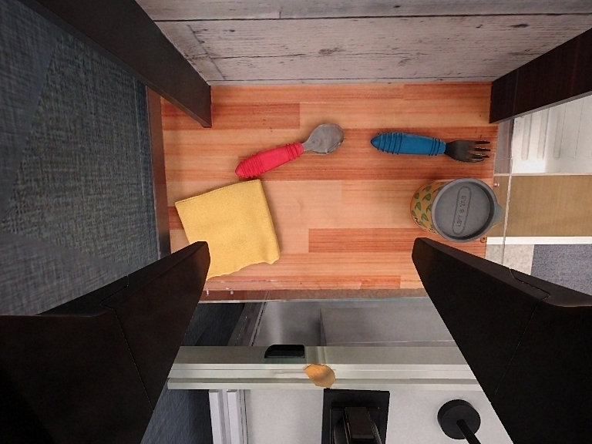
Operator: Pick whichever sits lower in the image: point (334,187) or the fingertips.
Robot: The fingertips
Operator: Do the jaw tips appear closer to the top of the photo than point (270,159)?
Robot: No
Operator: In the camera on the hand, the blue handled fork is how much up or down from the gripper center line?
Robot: Up: 1.9 centimetres
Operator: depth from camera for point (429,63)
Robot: 25.3 centimetres
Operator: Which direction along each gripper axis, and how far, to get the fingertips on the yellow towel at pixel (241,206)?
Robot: Left: 6.8 centimetres, down: 5.4 centimetres and forward: 19.6 centimetres
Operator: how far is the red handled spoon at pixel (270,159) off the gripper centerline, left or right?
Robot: Left: 3.2 centimetres
